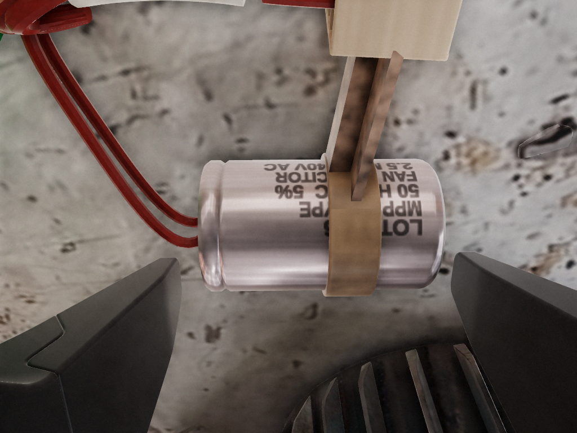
What distance separates the surface at 96,164 from the camera? Answer in a sentence. -> The image puts the surface at 96,164 at a depth of 4.5 inches.
Range to the electrical component at pixel 359,241? Answer in a sentence. -> The camera sees the electrical component at pixel 359,241 at a depth of 3.6 inches.
Depth to the surface at 511,230, please. Answer in a sentence. -> Measured from the camera, the surface at 511,230 is 5.0 inches away.
closer one? the surface at 450,211 / the surface at 524,318
Answer in a sentence. -> Of the surface at 450,211 and the surface at 524,318, the shallower in depth is the surface at 524,318.
Could you estimate how far the surface at 195,273 is from the camera? Answer in a sentence. -> The camera is separated from the surface at 195,273 by 5.2 inches.
How far is the surface at 520,407 from where the picture was taken? Tell me briefly. -> The depth of the surface at 520,407 is 3.4 inches.
Is the surface at 418,50 less than 5 inches out from the lens? -> yes
What is the true 3D distance from the surface at 96,164 to the electrical component at pixel 359,241? Answer in a sentence. -> As the crow flies, the surface at 96,164 to the electrical component at pixel 359,241 is 2.6 inches.
